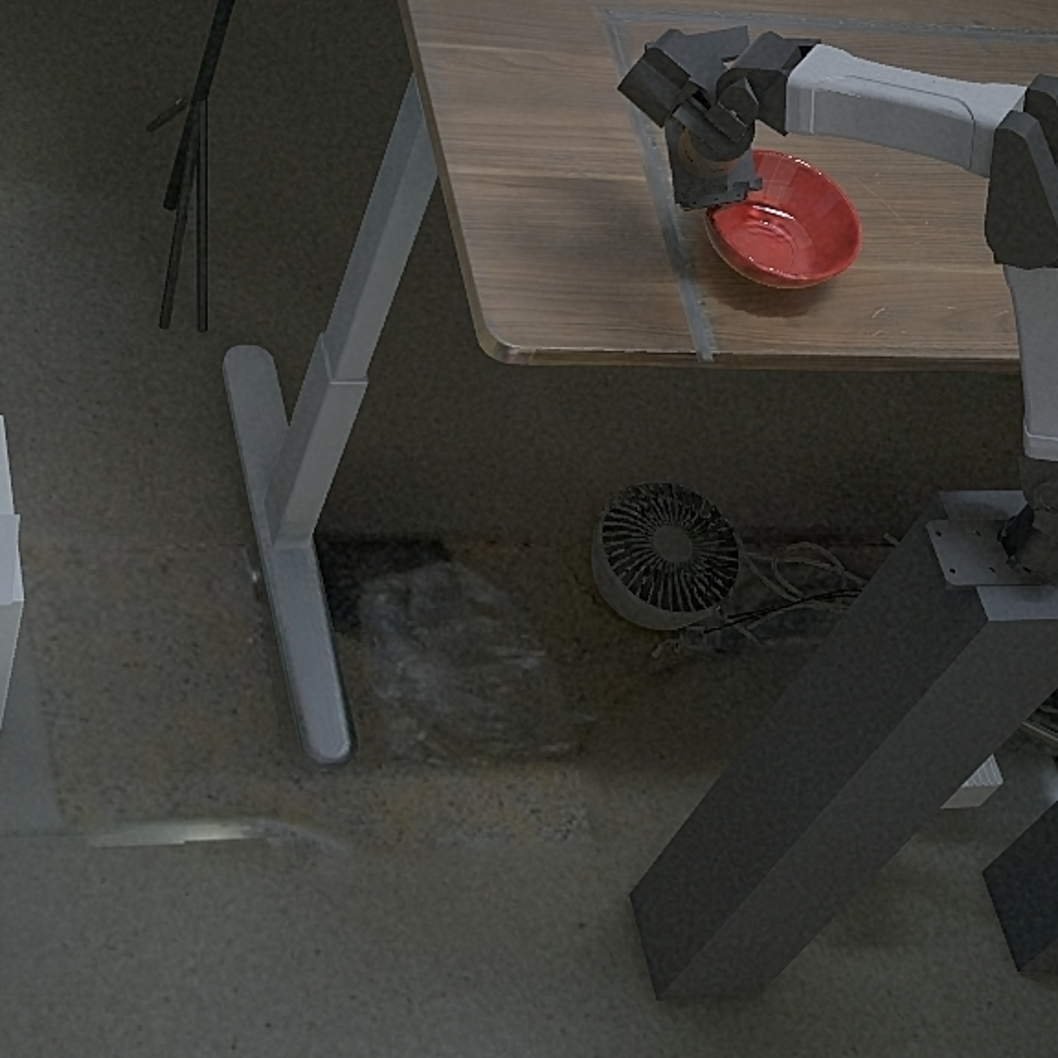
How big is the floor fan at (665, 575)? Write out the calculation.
Physical size ≈ 21.3 cm
Edges: (665, 481), (665, 630)
Size in pixels = 630 - 481 = 149 px
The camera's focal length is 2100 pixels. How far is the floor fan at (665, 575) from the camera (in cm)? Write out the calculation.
Distance = focal length * physical size / size in pixels = 2100 * 21.3 / 149 = 300.2 cm
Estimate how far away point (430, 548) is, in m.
2.866
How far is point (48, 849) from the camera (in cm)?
248.8
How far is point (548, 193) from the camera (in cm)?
204.1
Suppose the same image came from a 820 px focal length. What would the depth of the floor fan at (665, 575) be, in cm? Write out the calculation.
Distance = focal length * physical size / size in pixels = 820 * 21.3 / 149 = 117.2 cm
